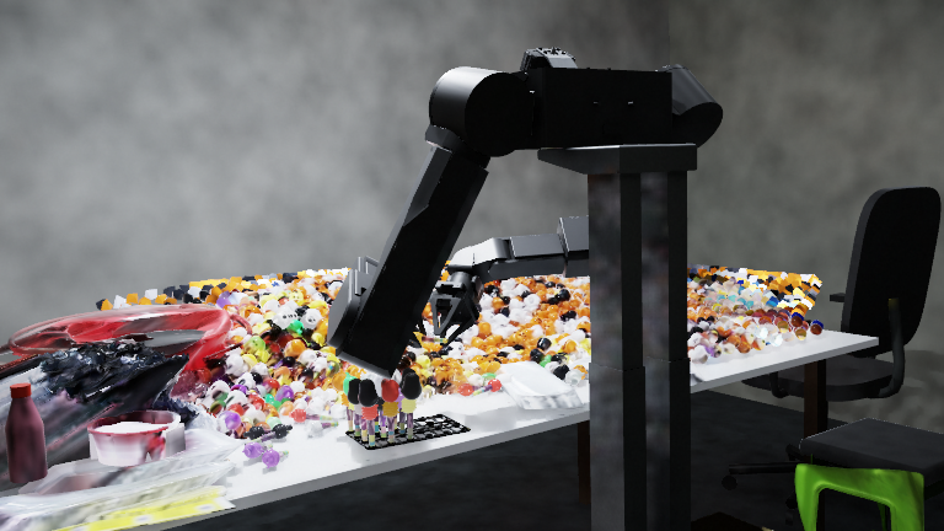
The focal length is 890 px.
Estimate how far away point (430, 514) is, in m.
3.162
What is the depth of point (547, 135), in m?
1.297
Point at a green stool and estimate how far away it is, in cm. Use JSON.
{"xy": [892, 466], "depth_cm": 181.2}
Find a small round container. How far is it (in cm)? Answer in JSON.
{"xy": [114, 450], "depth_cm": 134.3}
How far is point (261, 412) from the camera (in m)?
1.722
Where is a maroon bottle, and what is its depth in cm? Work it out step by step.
Position in the image: (25, 456)
Opposite edges: (20, 383), (29, 481)
Apparent size = sqrt((29 - 20)^2 + (481 - 383)^2) = 98 px
Real size ≈ 14.6 cm
Depth = focal length * real size / apparent size = 890 * 14.6 / 98 = 132.6 cm
